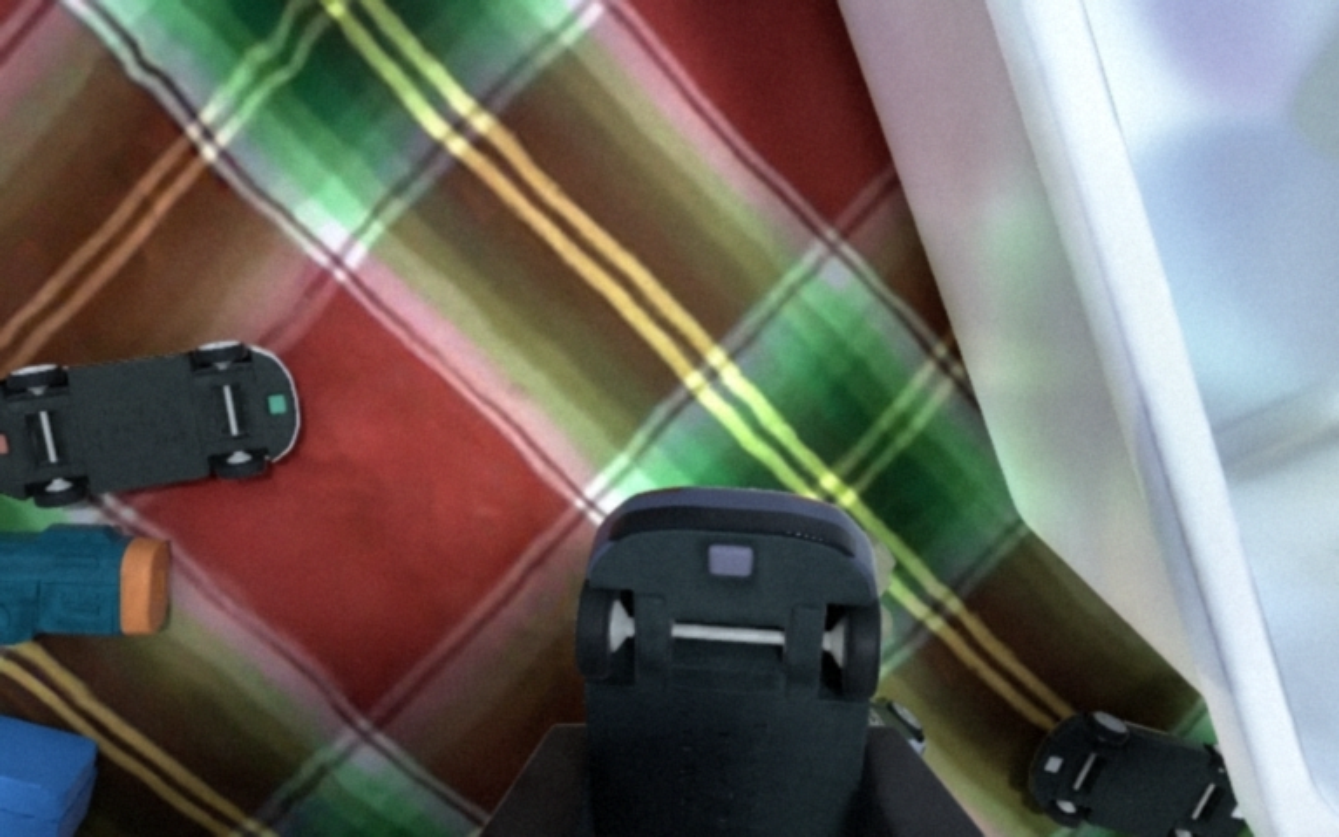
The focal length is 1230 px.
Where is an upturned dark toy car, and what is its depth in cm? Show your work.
Position in the image: (157, 438)
Edges: (137, 357), (154, 484)
Size in the image = sqrt((154 - 137)^2 + (484 - 357)^2) = 128 px
Real size: about 2.6 cm
Distance from the camera = focal length * real size / size in the image = 1230 * 2.6 / 128 = 25.0 cm
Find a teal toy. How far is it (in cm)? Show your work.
Position in the image: (98, 562)
Edges: (84, 523), (84, 634)
Size in the image = 634 - 523 = 111 px
Real size: about 2.3 cm
Distance from the camera = focal length * real size / size in the image = 1230 * 2.3 / 111 = 25.5 cm
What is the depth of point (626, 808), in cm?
12.8
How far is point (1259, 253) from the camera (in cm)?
28.5
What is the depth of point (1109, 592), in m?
0.23
